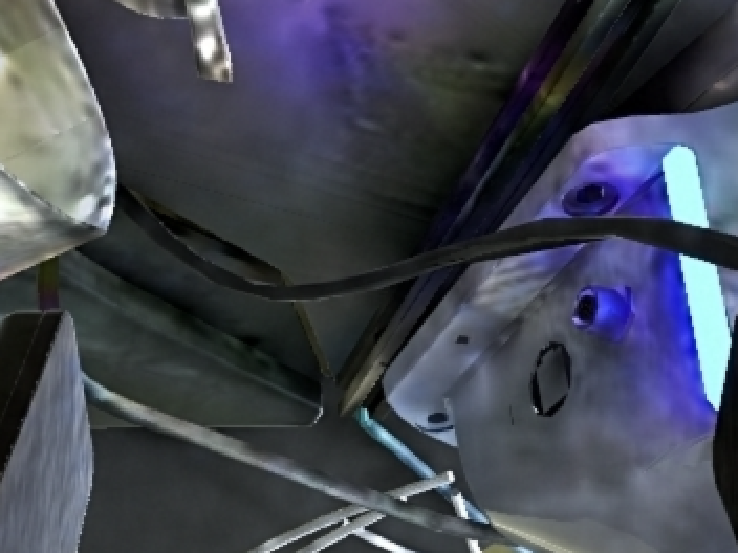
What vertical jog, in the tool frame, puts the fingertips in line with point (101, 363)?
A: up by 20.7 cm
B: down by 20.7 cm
B
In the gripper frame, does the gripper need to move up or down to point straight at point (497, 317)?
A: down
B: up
A
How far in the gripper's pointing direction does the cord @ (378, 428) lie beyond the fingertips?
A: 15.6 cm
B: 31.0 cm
B
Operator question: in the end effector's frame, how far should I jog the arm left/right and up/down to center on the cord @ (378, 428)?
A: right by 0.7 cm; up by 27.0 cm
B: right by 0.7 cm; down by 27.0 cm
B
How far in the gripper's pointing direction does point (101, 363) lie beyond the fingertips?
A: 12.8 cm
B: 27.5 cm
B
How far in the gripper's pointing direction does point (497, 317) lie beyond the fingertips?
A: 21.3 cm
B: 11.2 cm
A
